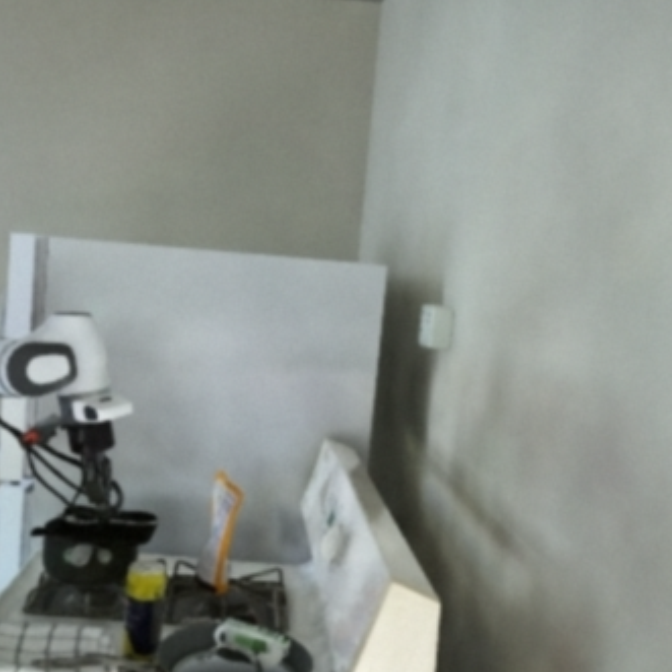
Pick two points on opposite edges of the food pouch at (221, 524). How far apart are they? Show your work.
True size ~ 18.6 cm
Opposite edges: (208, 590), (230, 483)
Size in pixels = sqrt((230 - 208)**2 + (590 - 483)**2) = 109 px
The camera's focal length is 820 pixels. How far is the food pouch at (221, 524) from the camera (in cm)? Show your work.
Depth = focal length * true size / size in pixels = 820 * 18.6 / 109 = 139.9 cm
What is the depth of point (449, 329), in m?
1.518
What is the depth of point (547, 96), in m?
1.127
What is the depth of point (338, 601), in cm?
104.8
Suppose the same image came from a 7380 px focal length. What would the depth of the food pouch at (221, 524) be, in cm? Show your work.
Depth = focal length * true size / size in pixels = 7380 * 18.6 / 109 = 1259.3 cm
